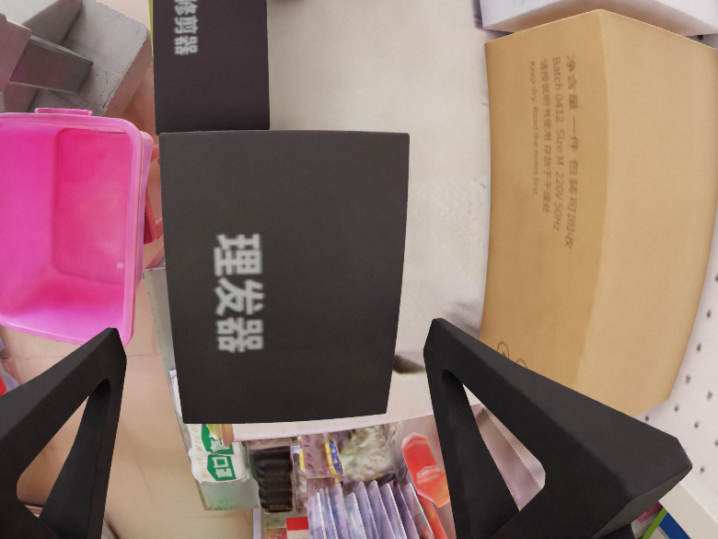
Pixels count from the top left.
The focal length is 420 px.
**Question:** Which is nearer in depth, the black hair clipper box at pixel [305, 304] or the spot at pixel [614, 375]? Format: JSON
**Answer:** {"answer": "black hair clipper box at pixel [305, 304]"}

**Question:** How far does the pink plastic basket at pixel [56, 231] lie from the point of view of this shot, in cm? Format: JSON
**Answer:** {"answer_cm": 99.2}

**Question:** For this image, determine the depth of the mask bag at pixel [201, 470]. [cm] Format: JSON
**Answer:** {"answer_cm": 96.1}

**Question:** Could you estimate how far the cardboard box at pixel [564, 107] is from the camera, in cm? Format: JSON
**Answer:** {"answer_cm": 20.5}

**Question:** Tell which is farther away: the spot at pixel [638, 348] or the spot at pixel [285, 212]. Format: JSON
**Answer:** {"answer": "spot at pixel [638, 348]"}

**Question:** How long would a straight line from the mask bag at pixel [201, 470] to the pink plastic basket at pixel [56, 231] be, in cm? Format: JSON
**Answer:** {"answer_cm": 81.2}

